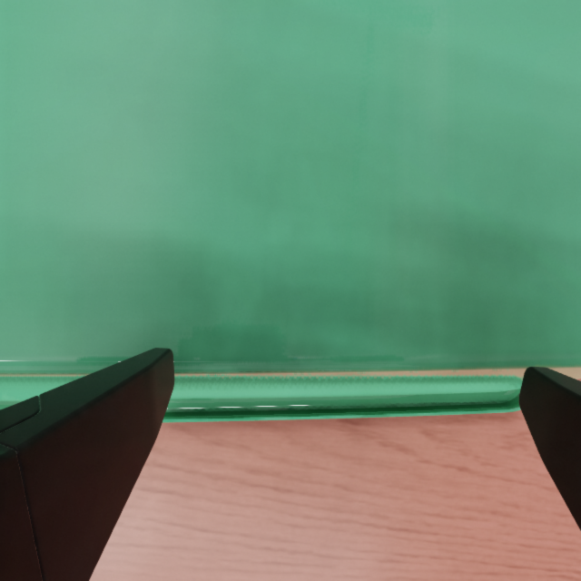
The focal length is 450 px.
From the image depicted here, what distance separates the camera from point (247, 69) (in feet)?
0.521

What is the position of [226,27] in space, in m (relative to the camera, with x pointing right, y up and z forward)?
(-0.023, 0.094, 0.160)

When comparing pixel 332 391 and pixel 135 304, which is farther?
pixel 332 391

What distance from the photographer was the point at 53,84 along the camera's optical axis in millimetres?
149

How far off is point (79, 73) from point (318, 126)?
83 millimetres

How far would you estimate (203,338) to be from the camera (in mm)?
142

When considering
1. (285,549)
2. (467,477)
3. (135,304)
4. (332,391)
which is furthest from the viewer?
(467,477)

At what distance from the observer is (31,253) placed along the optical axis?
0.140 m

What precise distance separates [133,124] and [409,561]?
27.3 centimetres

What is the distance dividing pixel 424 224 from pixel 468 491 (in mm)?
197

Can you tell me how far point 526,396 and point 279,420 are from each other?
0.595 feet

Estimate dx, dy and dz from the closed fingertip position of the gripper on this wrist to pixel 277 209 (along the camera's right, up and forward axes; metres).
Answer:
(-0.018, 0.049, 0.043)

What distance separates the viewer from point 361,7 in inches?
6.65

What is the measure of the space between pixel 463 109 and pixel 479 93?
0.40 inches

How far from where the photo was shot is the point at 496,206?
16.3cm

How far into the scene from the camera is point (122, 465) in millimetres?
85

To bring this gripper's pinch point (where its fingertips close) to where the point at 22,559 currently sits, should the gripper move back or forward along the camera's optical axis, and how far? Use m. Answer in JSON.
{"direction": "back", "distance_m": 0.048}

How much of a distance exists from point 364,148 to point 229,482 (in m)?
0.198

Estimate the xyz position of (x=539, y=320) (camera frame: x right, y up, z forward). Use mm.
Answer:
(88, -10, 159)

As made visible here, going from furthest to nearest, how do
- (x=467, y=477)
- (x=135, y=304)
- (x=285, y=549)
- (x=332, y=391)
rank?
(x=467, y=477)
(x=285, y=549)
(x=332, y=391)
(x=135, y=304)

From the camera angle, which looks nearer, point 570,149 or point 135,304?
point 135,304

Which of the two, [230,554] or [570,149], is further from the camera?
[230,554]

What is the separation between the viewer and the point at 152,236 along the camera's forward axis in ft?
0.477

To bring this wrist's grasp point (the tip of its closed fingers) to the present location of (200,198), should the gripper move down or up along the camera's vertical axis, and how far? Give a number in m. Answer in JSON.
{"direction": "up", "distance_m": 0.052}

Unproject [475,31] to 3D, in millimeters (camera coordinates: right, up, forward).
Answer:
(72, 101, 174)

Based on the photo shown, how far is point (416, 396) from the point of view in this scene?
0.275 meters

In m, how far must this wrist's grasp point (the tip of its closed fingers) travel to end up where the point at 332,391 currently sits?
0.128
